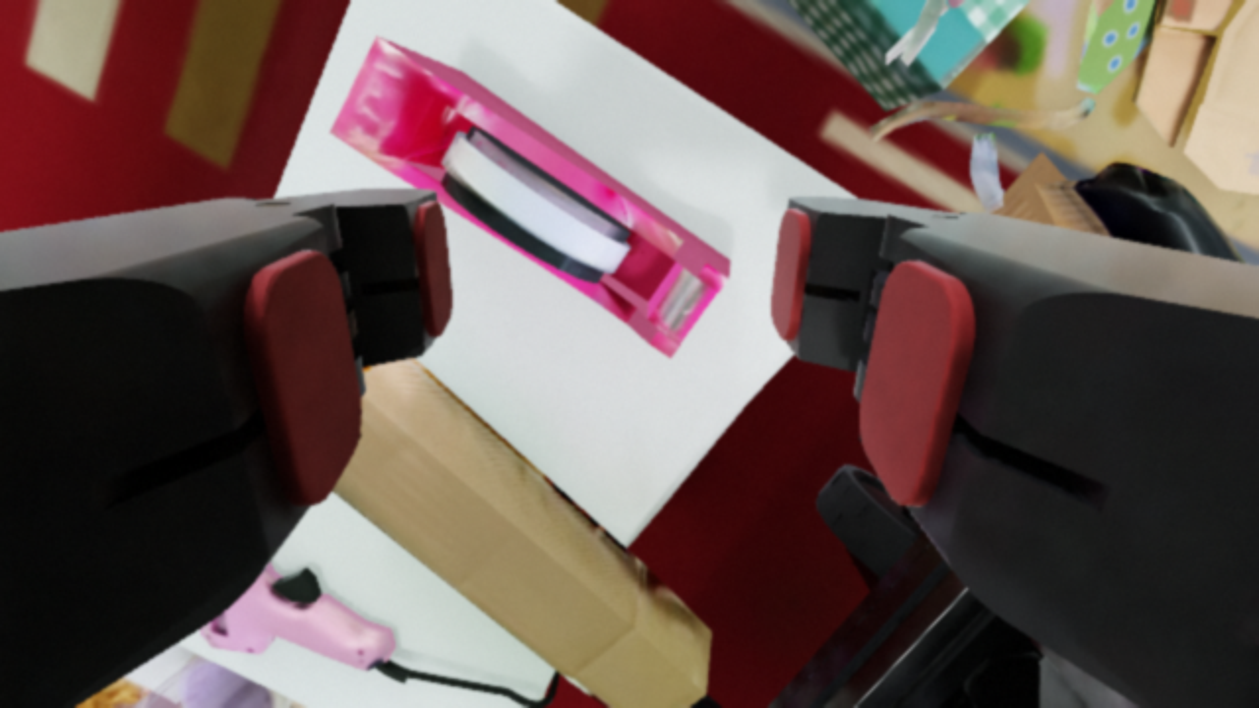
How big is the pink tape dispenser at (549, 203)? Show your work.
Actual size ≈ 16.8 cm
Opposite edges: (356, 76), (705, 307)
Apparent size = √((705 − 356)² + (307 − 76)²) = 419 px
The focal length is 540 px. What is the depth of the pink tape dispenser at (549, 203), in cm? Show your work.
Distance from the camera = focal length × actual size ÷ apparent size = 540 × 16.8 ÷ 419 = 21.7 cm
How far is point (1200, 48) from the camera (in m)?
0.45
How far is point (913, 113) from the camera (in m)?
0.46
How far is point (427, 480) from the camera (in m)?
0.30
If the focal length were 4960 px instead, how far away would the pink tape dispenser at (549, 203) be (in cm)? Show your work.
Distance from the camera = focal length × actual size ÷ apparent size = 4960 × 16.8 ÷ 419 = 198.9 cm
